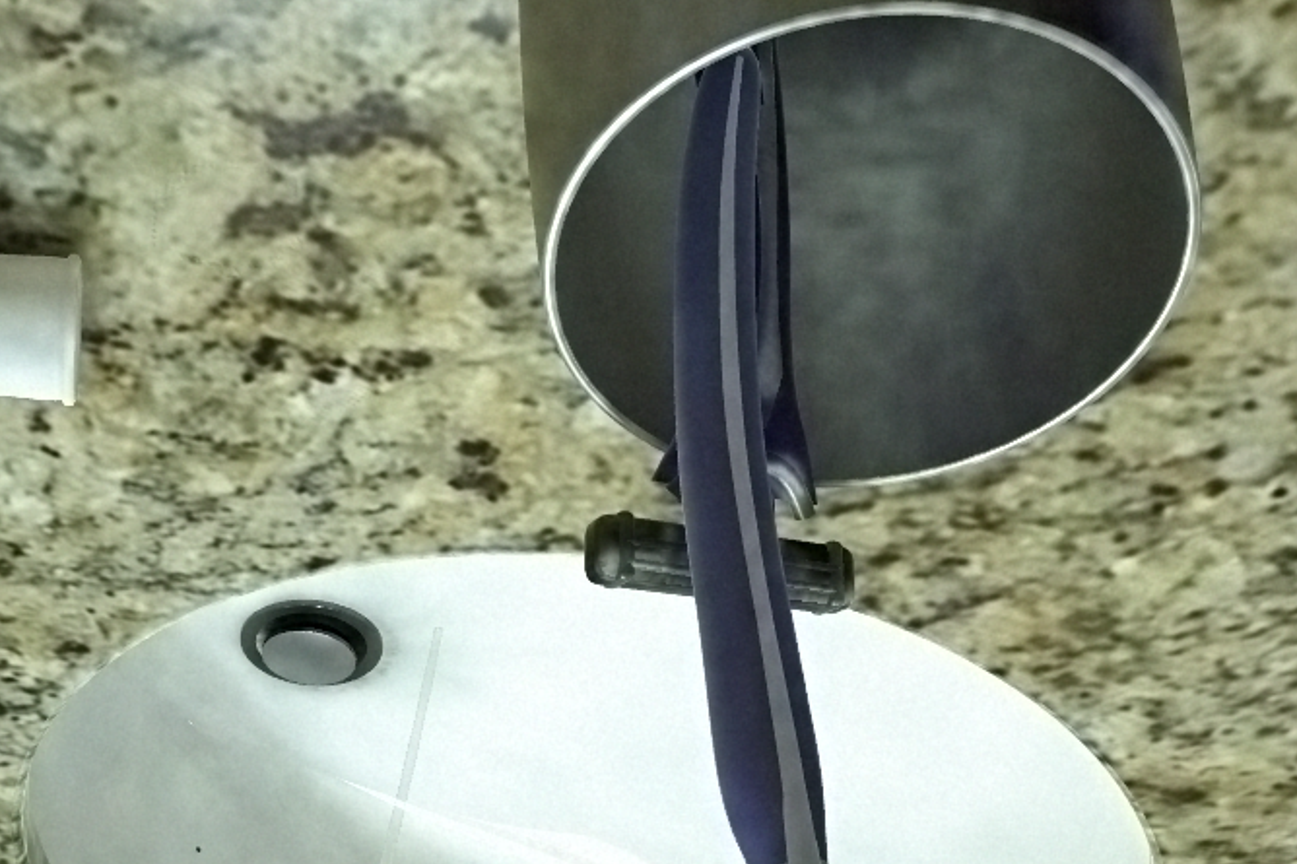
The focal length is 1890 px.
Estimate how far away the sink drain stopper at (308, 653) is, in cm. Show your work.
Actual span: about 3.7 cm
Edges: (262, 653), (355, 653)
Apparent span = 355 - 262 = 93 px
Depth = focal length * actual span / apparent span = 1890 * 3.7 / 93 = 75.2 cm
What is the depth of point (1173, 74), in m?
0.215
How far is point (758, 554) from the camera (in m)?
0.195
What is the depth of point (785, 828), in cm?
17.9
